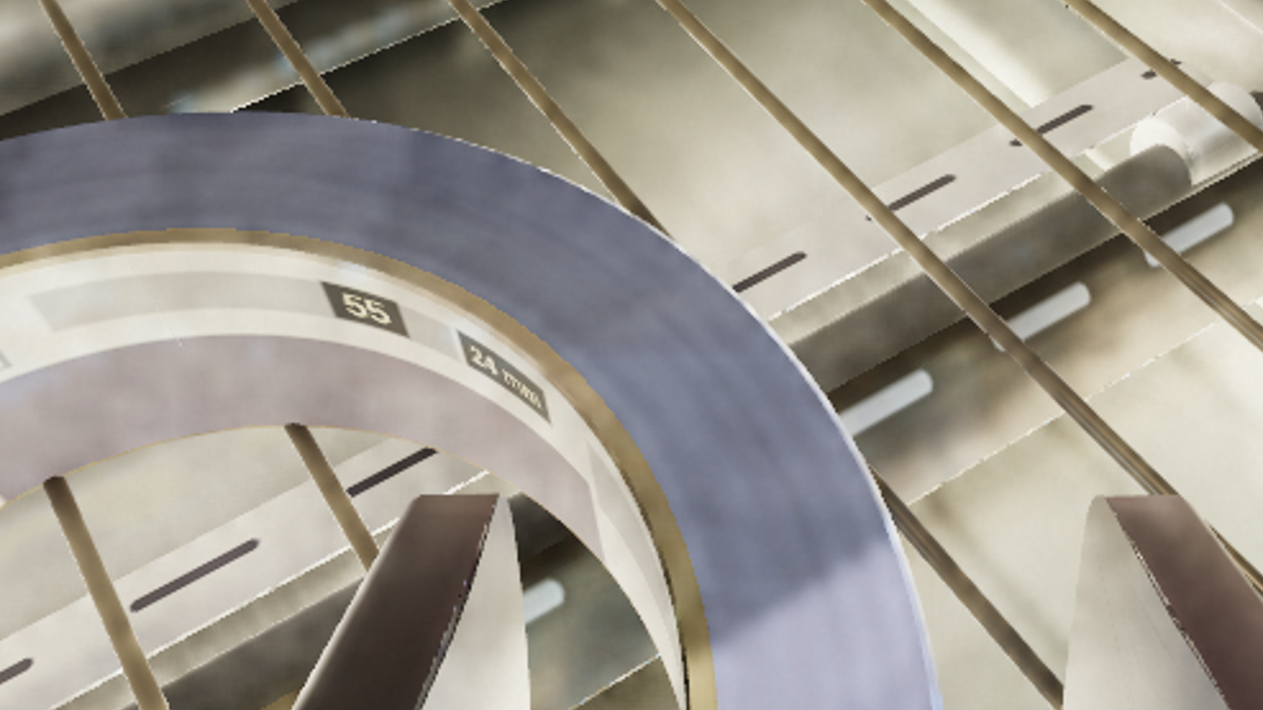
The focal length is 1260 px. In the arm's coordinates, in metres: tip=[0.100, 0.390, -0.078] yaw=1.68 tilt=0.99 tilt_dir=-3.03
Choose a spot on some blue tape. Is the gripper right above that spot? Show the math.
Blue tape: pixel (137, 293)
Going straight down, the gripper lands at: (787, 680)
Gap right in the picture ≈ -0.052 m
Gap up in the picture ≈ 0.024 m
Picture right, in the arm's axes = (cos(yaw), sin(yaw)) = (cos(1.68), sin(1.68)) = (-0.109, 0.994)
Picture up, in the arm's axes = (-sin(yaw), cos(yaw)) = (-0.994, -0.109)
Move = gap right · picture right + gap up · picture up = -0.052 · (-0.109, 0.994) + 0.024 · (-0.994, -0.109) = (-0.018, -0.054) m
New position = tip + move = (0.100, 0.390) + (-0.018, -0.054) = (0.082, 0.336) m
Length of the move = √((-0.018)² + (-0.054)²) = 0.057 m
Lined up (within 0.02 m)? 0.057 ≥ 0.02, so no
